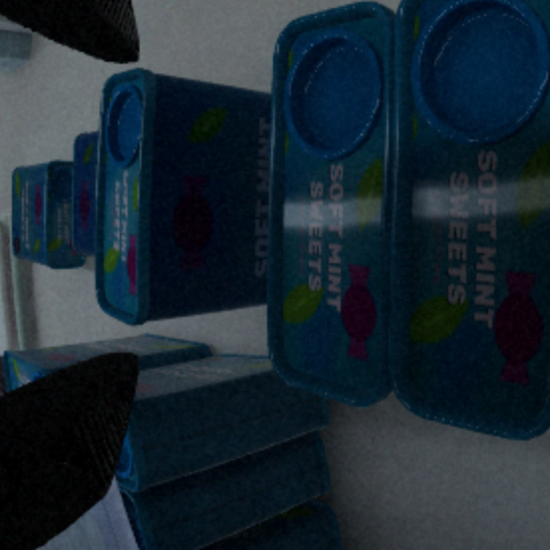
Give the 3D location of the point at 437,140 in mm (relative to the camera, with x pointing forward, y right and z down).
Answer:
(102, 30, -24)

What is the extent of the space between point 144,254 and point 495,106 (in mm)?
123

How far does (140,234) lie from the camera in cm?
18.2

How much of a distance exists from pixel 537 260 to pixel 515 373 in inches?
0.81

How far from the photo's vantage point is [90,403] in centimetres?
14.5

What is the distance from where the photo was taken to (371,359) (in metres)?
0.119

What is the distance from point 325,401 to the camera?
0.875 ft

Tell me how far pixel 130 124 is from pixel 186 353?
16.1 cm

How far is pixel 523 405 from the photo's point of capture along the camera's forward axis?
3.70 inches

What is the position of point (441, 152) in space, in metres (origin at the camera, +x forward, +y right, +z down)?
(0.101, 0.030, -0.022)

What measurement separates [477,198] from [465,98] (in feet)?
0.063

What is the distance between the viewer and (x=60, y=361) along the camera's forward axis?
0.970ft

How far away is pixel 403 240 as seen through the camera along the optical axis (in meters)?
0.108

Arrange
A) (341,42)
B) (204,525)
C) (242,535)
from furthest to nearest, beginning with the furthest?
(242,535) → (204,525) → (341,42)

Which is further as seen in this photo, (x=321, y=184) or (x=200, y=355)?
(x=200, y=355)

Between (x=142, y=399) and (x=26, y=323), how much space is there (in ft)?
1.404

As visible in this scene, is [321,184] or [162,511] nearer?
[321,184]

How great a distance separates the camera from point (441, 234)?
0.103 meters

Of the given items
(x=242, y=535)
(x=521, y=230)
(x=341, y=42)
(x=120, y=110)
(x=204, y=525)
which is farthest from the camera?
(x=242, y=535)

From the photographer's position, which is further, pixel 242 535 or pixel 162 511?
pixel 242 535

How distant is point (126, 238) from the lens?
7.67 inches

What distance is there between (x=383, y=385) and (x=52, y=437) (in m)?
0.075

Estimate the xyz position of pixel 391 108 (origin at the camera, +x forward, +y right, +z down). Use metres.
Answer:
(0.106, 0.022, -0.031)
